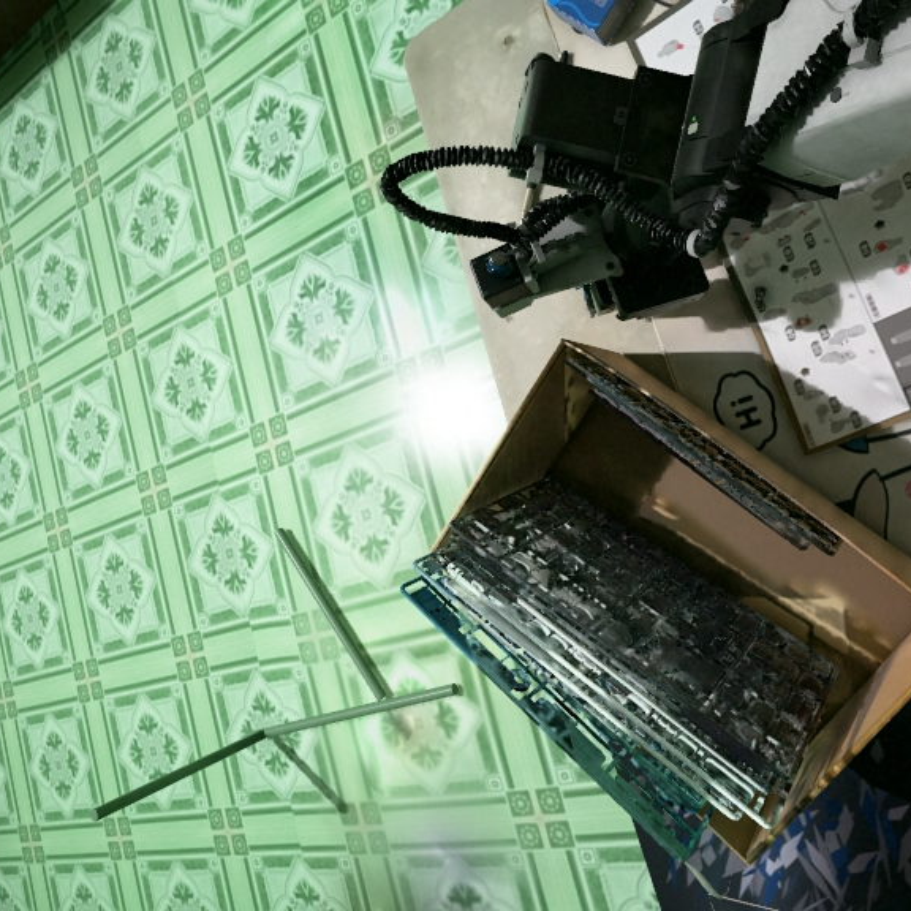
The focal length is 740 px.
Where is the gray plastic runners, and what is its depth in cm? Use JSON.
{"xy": [808, 684], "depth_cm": 49.7}
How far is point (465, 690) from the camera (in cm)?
101.7
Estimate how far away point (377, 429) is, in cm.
107.7
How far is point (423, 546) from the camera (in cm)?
104.4
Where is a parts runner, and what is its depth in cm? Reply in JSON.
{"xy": [554, 720], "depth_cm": 46.9}
